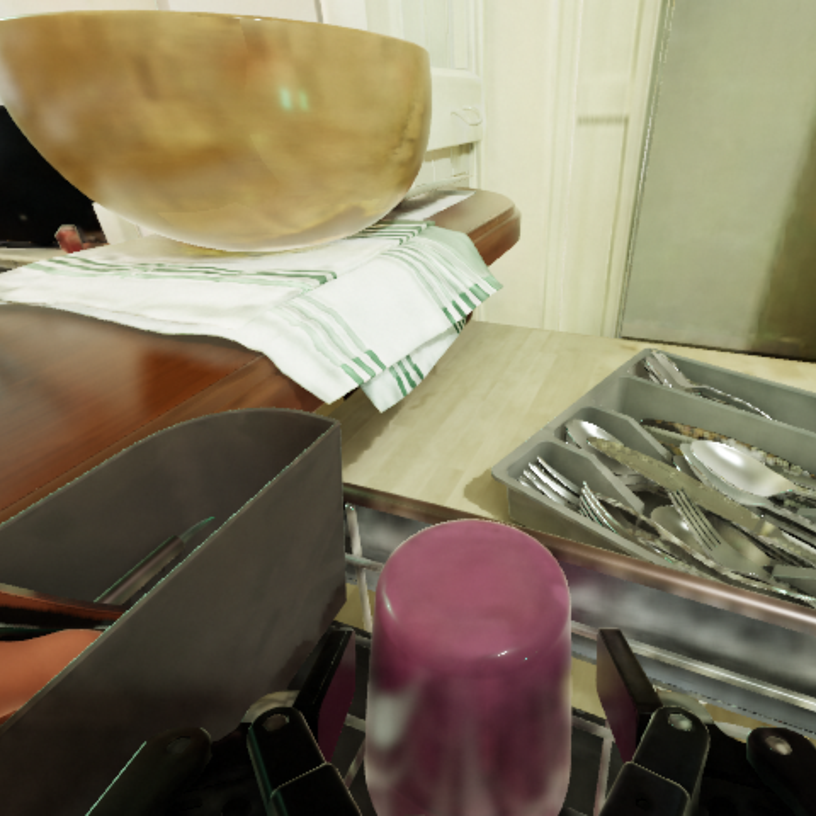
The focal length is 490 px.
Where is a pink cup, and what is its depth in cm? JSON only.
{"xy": [459, 629], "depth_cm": 12.7}
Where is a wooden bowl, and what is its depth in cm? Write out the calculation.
Location: (352, 143)
Opposite edges: (191, 244), (202, 12)
Apparent span = √((202 − 191)² + (244 − 12)²) = 232 px
True span ≈ 13.7 cm
Depth = focal length × true span / apparent span = 490 × 13.7 / 232 = 28.9 cm
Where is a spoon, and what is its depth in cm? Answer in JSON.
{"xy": [740, 468], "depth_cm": 36.2}
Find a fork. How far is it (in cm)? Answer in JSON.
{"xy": [723, 558], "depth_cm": 30.0}
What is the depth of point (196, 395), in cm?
20.4
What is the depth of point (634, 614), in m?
0.184
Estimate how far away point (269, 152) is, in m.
0.275
